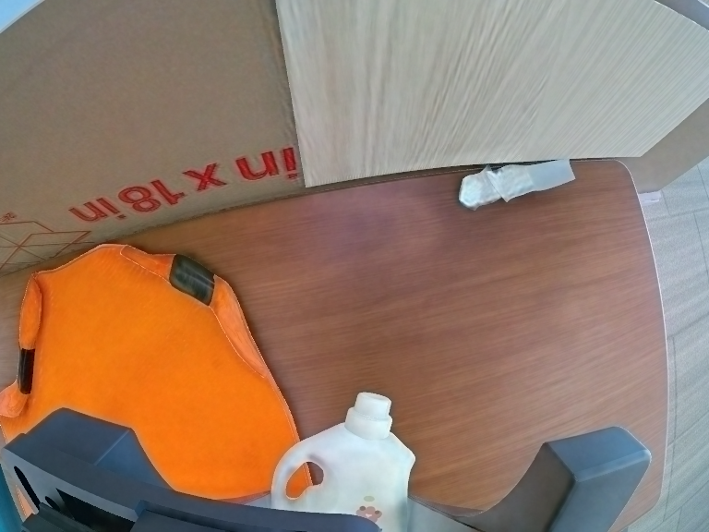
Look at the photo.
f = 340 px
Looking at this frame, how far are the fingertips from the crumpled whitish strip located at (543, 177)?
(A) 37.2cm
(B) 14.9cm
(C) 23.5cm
(C) 23.5cm
